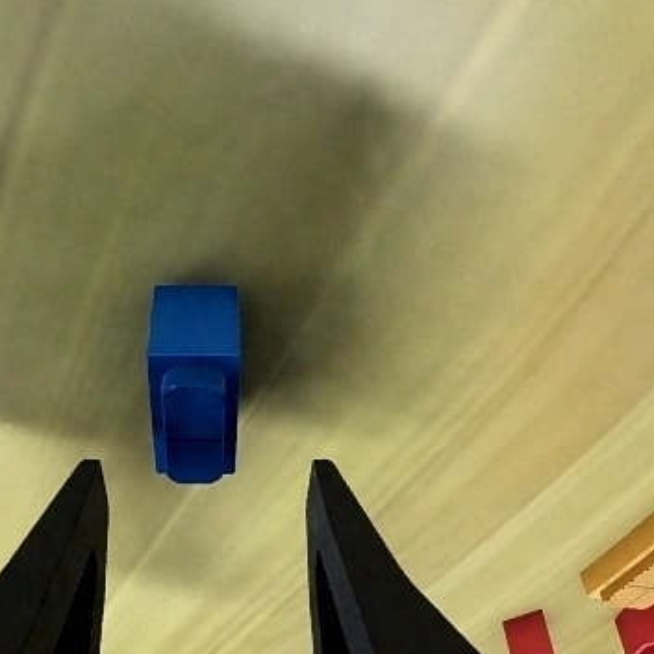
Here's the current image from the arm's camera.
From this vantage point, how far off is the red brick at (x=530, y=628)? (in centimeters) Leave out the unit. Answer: 23.0
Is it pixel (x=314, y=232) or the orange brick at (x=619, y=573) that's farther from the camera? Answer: orange brick at (x=619, y=573)
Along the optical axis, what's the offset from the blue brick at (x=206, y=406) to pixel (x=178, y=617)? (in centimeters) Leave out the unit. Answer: 9.5
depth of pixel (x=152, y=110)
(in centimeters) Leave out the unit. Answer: 10.4
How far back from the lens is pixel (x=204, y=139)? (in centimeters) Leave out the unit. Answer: 10.8
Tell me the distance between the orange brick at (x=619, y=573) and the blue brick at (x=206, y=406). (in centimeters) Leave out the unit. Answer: 16.2
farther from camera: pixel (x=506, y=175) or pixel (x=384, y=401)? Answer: pixel (x=384, y=401)
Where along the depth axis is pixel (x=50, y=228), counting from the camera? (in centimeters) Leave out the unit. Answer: 11.4
